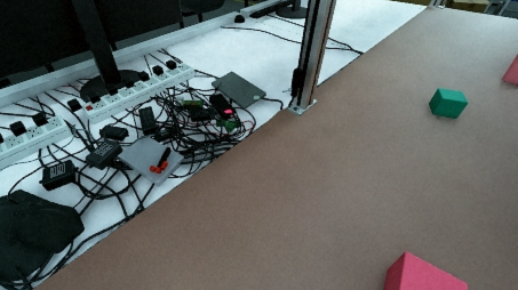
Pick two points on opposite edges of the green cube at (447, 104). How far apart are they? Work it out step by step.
Real span ≈ 6.4 cm
Opposite edges: (445, 116), (450, 90)
Apparent span = √((450 − 445)² + (116 − 90)²) = 26 px
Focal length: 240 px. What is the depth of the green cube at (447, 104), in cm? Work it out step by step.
Depth = focal length × real span / apparent span = 240 × 6.4 / 26 = 59.1 cm
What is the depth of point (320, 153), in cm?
51.9
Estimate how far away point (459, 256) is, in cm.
35.6
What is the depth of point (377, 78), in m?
0.746
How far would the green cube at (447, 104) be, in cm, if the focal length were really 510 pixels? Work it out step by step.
Depth = focal length × real span / apparent span = 510 × 6.4 / 26 = 125.5 cm
